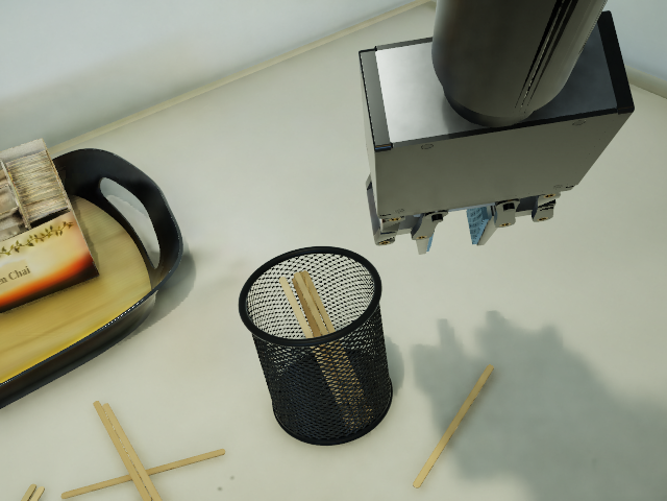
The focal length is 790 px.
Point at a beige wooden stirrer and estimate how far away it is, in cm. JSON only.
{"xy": [477, 388], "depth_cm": 53.3}
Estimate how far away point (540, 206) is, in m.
0.40
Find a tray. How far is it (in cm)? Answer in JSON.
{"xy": [90, 315], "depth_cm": 65.1}
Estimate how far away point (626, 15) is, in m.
0.80
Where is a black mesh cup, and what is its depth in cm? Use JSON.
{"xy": [300, 380], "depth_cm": 48.1}
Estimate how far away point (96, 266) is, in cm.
70.2
